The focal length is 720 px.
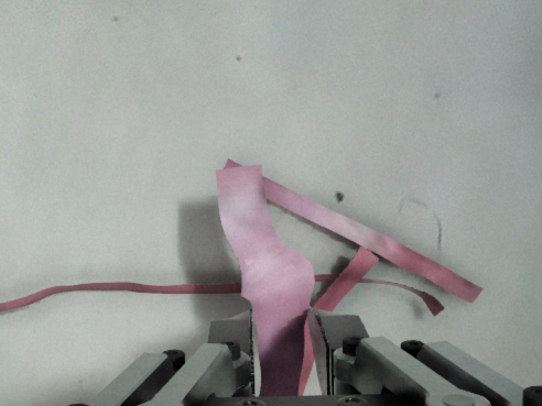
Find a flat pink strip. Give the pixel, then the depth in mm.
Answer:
(470, 292), 277 mm

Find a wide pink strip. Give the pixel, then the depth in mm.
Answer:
(286,302), 227 mm

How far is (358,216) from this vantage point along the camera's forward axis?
0.896ft

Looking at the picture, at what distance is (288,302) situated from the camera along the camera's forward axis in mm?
227

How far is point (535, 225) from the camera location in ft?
0.90

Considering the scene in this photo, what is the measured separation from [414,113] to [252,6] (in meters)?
0.07

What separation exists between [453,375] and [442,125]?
0.14 meters

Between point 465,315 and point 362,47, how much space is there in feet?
0.36

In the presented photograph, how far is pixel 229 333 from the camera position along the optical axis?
18.8 cm

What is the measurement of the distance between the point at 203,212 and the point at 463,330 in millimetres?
110

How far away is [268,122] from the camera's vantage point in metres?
0.27

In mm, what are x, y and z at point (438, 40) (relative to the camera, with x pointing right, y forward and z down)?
(60, 264, -59)

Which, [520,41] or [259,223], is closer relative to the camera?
[259,223]

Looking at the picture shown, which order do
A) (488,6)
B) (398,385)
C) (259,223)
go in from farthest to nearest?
(488,6)
(259,223)
(398,385)

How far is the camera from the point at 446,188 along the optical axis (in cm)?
27.2

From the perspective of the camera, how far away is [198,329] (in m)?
0.28

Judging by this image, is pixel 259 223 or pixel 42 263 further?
pixel 42 263

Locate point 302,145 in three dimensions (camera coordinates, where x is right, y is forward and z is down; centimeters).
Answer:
(1.2, 26.8, -2.1)

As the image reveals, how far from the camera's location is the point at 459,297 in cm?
27.7
